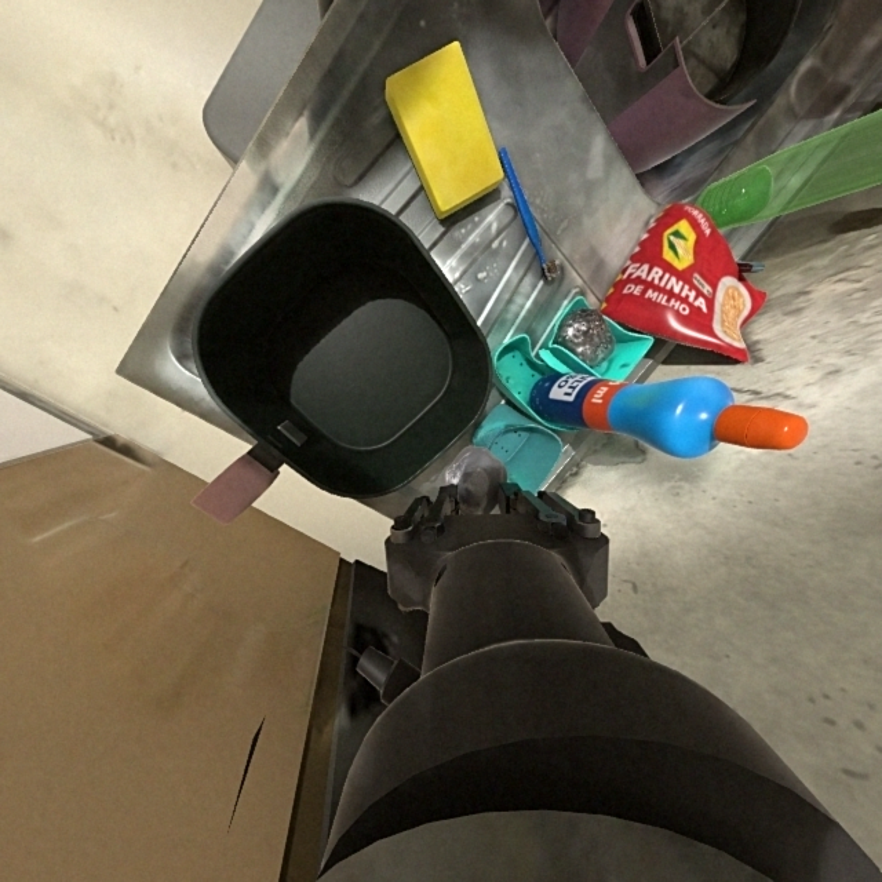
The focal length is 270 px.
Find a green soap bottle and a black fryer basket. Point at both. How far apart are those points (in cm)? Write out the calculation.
Green soap bottle: pixel (819, 161), depth: about 27.7 cm
Black fryer basket: pixel (299, 349), depth: about 32.8 cm
Gap in the image plane: about 58.0 cm
Depth gap = 32.8 - 27.7 = 5.1 cm
Total distance = sqrt(gap in the image plane^2 + depth gap^2) = sqrt(58.0^2 + 5.1^2) = 58.2 cm
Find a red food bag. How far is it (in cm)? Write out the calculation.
Pixel: (673, 272)
Edges: (672, 341), (712, 221)
Span in pixels = sqrt((712 - 672)^2 + (341 - 221)^2) = 126 px
Physical span: about 16.9 cm
Distance = focal length * physical span / span in pixels = 270 * 16.9 / 126 = 36.2 cm
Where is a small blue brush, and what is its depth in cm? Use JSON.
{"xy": [528, 217], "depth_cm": 33.8}
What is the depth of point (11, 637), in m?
0.510
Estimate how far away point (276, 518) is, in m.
1.227
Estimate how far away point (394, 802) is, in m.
0.031
